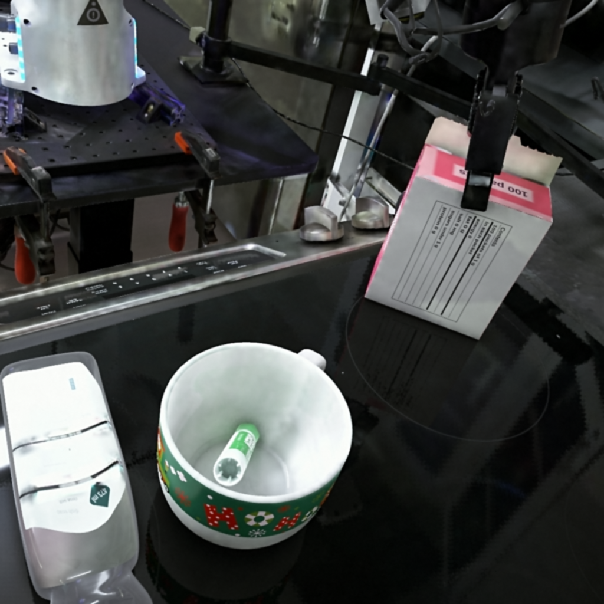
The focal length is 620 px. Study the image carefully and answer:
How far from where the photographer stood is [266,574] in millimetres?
405

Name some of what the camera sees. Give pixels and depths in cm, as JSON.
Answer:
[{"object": "plastic bottle", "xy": [74, 561], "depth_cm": 33.7}, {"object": "stove knob", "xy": [326, 219], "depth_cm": 69.9}]

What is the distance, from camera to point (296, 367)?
1.419ft

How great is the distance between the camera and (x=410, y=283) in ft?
1.983

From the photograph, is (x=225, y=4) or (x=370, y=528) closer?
(x=370, y=528)

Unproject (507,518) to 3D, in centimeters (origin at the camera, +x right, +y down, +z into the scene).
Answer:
(15.9, 16.7, 47.7)

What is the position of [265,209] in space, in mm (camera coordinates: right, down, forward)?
(-112, -280, 1871)

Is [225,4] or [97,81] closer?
[97,81]

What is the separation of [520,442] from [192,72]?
76.0cm

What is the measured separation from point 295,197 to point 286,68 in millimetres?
854

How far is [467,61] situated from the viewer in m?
1.319

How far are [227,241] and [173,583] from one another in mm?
1820

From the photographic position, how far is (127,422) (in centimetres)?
46.5

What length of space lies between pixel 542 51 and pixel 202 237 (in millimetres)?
509

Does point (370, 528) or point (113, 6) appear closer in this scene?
point (370, 528)

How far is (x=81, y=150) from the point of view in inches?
29.87

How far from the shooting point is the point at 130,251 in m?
0.931

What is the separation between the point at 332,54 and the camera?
1562 millimetres
